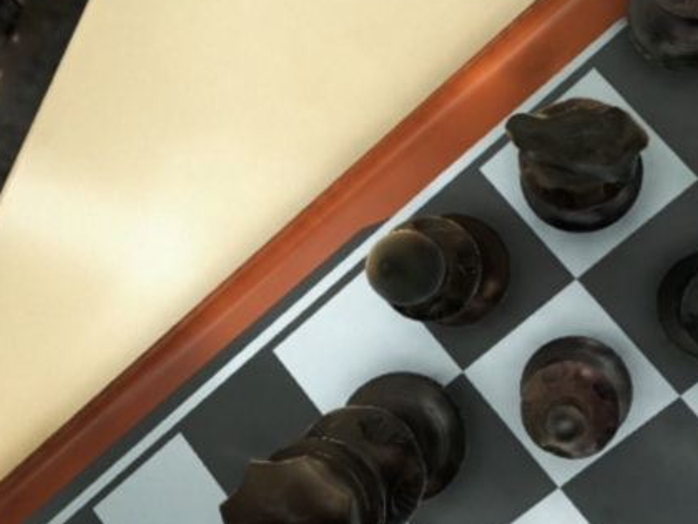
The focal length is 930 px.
the spot at 351,223 z distance from camera (centimeters):
26.9
the spot at 562,333 depth value (centimeters):
25.3
the spot at 359,34 camera range (centimeters):
28.9
closer to viewer the spot at 683,273 vs the spot at 78,361:
spot at 683,273
the spot at 648,59 camera distance (centimeters):
24.5
the spot at 228,328 depth (centimeters):
27.9
the spot at 78,361 → the spot at 683,273 length (centimeters):
19.4
